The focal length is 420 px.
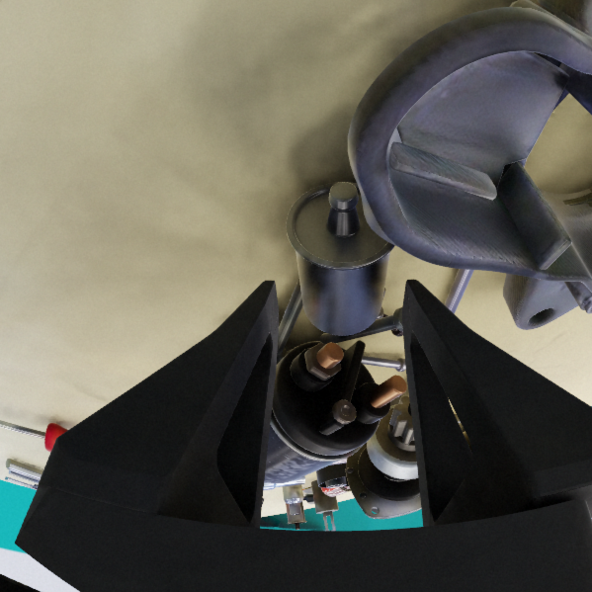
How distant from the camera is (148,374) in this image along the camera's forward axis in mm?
188

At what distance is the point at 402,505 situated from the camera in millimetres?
246

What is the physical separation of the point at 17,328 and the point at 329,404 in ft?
0.42

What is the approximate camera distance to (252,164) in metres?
0.10

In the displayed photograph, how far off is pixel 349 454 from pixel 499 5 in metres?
0.15

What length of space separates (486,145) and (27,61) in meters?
0.10

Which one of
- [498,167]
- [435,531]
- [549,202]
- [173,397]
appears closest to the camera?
[435,531]

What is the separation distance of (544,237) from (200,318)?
11.6 cm

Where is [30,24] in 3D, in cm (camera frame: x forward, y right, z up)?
(6.1, -5.7, 5.2)

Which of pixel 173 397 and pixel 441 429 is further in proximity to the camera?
pixel 441 429

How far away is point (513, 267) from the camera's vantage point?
0.264 ft

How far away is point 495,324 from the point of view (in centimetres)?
18.9

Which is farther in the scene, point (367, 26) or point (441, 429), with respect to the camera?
point (441, 429)

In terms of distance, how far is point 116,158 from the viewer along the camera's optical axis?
93mm

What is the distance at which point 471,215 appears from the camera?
0.08 metres

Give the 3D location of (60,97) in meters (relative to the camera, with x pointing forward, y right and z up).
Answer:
(0.077, -0.054, 0.041)

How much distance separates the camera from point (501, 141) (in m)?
0.08
